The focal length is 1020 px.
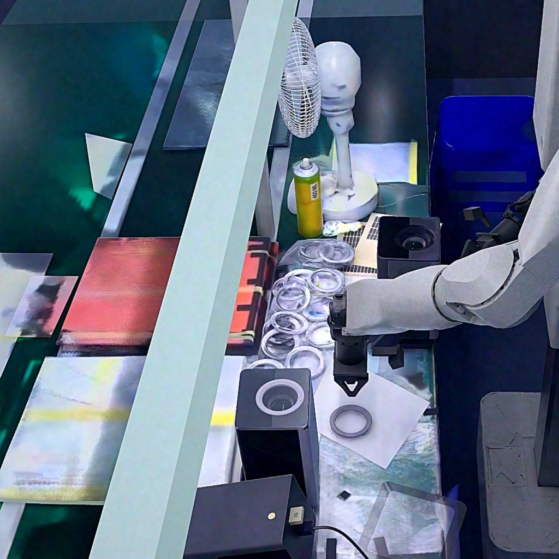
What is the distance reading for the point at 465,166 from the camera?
3163 mm

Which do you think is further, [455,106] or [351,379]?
[455,106]

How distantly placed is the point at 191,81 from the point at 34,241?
835 mm

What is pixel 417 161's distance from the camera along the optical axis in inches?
109.30

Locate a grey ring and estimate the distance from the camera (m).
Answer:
(342, 433), 2.046 m

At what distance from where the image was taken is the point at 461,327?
327.8 centimetres

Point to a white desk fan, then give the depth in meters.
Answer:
[362,195], 2.602 meters

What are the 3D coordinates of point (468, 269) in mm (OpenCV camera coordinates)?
(285, -15, 1546)

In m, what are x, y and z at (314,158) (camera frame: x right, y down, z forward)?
(0.097, -0.334, 2.827)

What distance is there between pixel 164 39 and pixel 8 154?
76.3 centimetres

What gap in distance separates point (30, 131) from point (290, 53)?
1.053m

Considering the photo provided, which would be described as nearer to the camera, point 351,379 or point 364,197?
point 351,379

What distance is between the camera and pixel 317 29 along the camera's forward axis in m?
3.405

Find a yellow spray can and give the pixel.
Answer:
(304, 195)

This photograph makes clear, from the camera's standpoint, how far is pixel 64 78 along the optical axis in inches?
129.15

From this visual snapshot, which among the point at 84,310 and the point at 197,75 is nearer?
the point at 84,310

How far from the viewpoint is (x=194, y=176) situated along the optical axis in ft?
9.228

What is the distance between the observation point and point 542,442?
2399 millimetres

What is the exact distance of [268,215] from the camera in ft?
8.225

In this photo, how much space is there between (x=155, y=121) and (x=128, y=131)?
0.288 ft
